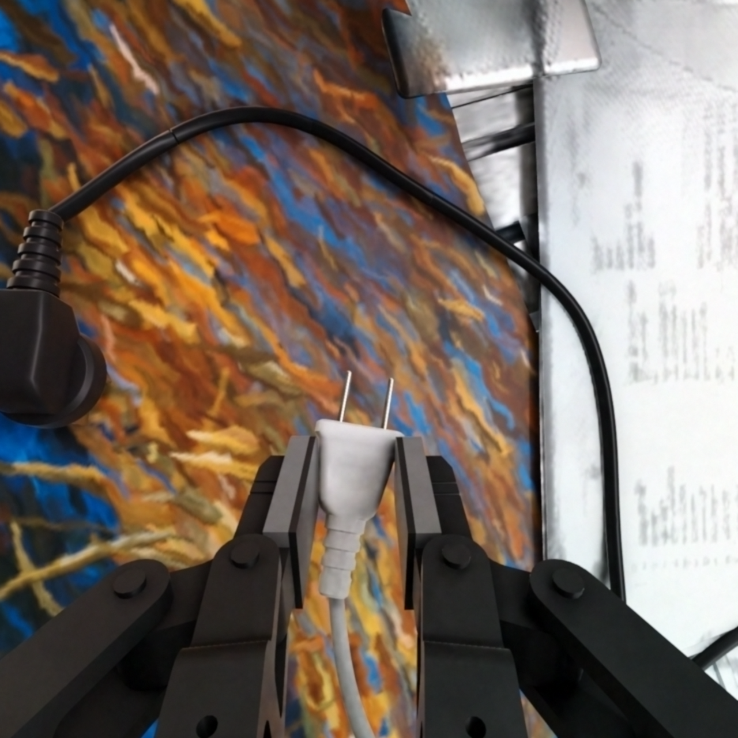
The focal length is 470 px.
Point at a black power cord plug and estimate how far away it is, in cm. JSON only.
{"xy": [32, 386], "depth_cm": 12.7}
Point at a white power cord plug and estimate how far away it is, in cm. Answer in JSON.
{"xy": [350, 450], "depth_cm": 12.6}
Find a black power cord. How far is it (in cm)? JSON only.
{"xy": [195, 128], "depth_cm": 17.7}
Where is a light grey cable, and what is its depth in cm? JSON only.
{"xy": [361, 720], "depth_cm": 11.0}
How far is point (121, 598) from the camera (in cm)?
7.7
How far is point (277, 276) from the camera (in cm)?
18.4
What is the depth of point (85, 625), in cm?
7.3
